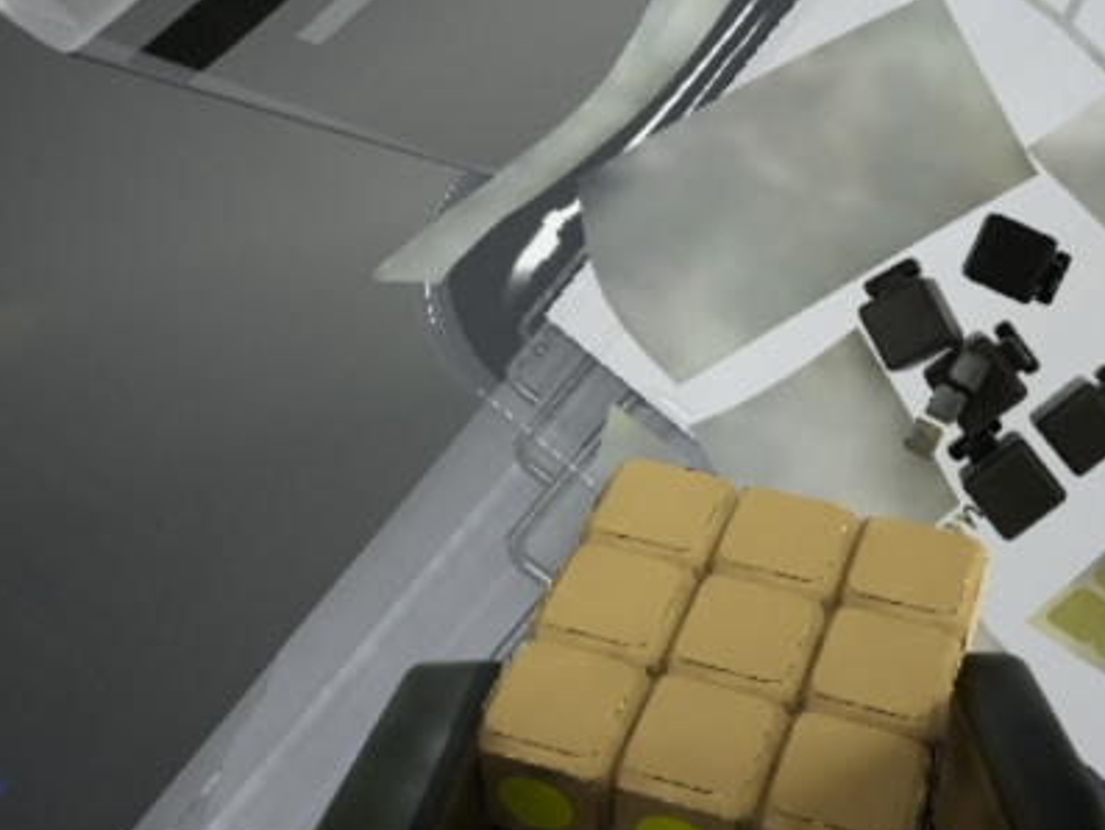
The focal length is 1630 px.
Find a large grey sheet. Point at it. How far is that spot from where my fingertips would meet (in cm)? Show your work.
Where the fingertips would meet: at (722, 776), depth ≈ 12.7 cm
Large grey sheet: at (766, 193), depth ≈ 44.8 cm
Forward = object depth − fingertip depth = 44.8 − 12.7 = 32.1 cm
Right of the fingertips ≈ 1.0 cm
Down from the fingertips ≈ -8.4 cm
Total distance = √(forward² + right² + down²) = √(32.1² + 1.0² + (-8.4)²) = 33.2 cm
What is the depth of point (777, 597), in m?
0.120
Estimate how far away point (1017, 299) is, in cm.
43.2
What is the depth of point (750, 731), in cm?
11.0
